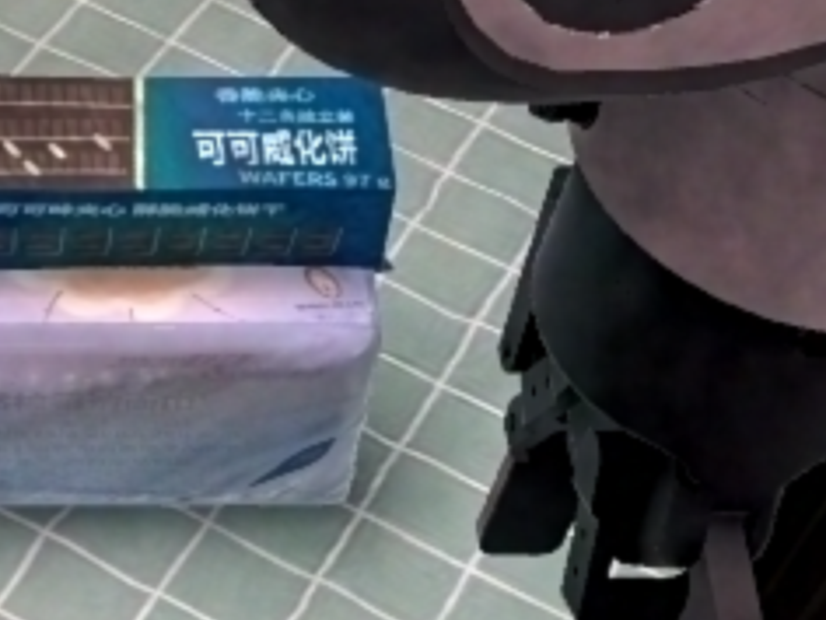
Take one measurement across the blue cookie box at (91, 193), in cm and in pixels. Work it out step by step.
True span ≈ 6.3 cm
Edge pixels: (91, 77), (91, 265)
Span in the image = 265 - 77 = 188 px
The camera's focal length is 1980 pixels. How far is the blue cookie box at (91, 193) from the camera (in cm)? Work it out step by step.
Distance from the camera = focal length · true span / span in the image = 1980 · 6.3 / 188 = 66.4 cm
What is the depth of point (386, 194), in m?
0.673
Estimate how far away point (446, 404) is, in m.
0.808
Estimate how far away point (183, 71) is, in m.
0.901
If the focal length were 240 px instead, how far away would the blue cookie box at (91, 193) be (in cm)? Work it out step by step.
Distance from the camera = focal length · true span / span in the image = 240 · 6.3 / 188 = 8.0 cm
